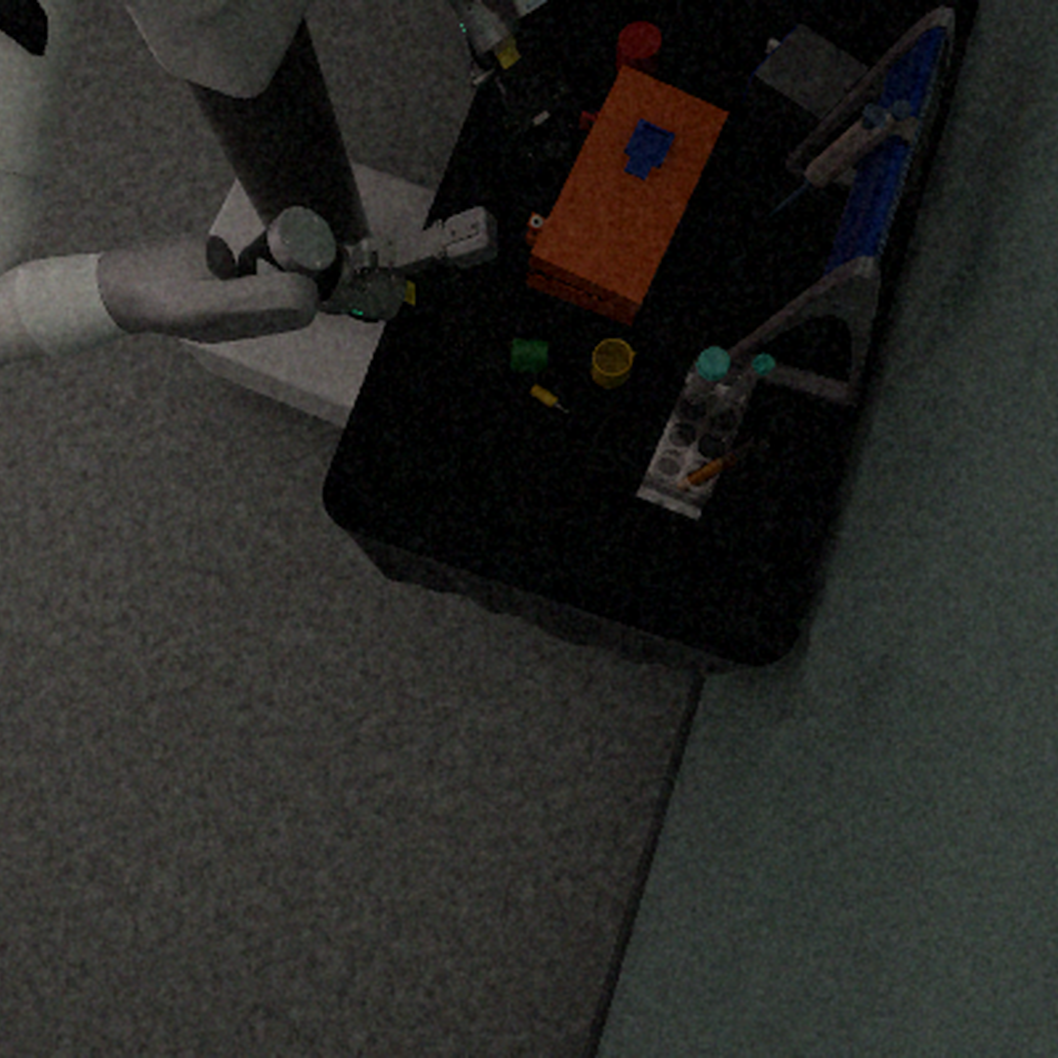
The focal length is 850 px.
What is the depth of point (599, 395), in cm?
106.8
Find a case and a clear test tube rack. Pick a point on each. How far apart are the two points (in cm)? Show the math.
Case: pixel (633, 231), depth: about 102.9 cm
Clear test tube rack: pixel (694, 440), depth: about 97.0 cm
Gap across the image: about 26.4 cm
Depth gap = 102.9 - 97.0 = 5.9 cm
Distance = sqrt(gap across the image^2 + depth gap^2) = sqrt(26.4^2 + 5.9^2) = 27.1 cm
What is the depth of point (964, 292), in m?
0.835
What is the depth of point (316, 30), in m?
2.091
